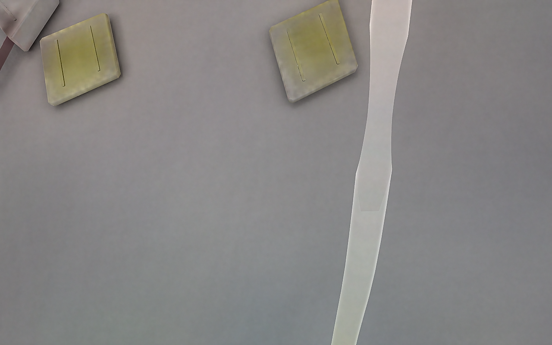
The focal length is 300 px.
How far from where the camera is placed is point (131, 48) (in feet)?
0.320

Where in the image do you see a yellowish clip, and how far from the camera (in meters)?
[305,60], 0.090 meters

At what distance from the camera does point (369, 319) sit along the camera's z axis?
0.070m

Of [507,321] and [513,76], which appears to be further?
[513,76]

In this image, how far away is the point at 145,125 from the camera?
8.8 centimetres

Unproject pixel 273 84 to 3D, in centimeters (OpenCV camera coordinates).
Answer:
(-0.1, -2.7, 9.1)

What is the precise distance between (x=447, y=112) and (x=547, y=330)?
5.8cm

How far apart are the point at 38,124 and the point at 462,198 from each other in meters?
0.122

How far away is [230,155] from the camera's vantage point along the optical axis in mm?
84

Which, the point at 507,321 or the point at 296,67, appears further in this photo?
the point at 296,67

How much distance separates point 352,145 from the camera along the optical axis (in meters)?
0.084

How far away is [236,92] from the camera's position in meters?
0.091

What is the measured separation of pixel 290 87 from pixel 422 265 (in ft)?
0.193

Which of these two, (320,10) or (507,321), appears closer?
(507,321)

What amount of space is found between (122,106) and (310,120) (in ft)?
0.185

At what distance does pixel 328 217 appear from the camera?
3.07 inches

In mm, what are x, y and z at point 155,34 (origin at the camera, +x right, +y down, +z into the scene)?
(-40, -46, 99)

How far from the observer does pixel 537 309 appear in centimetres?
7.0
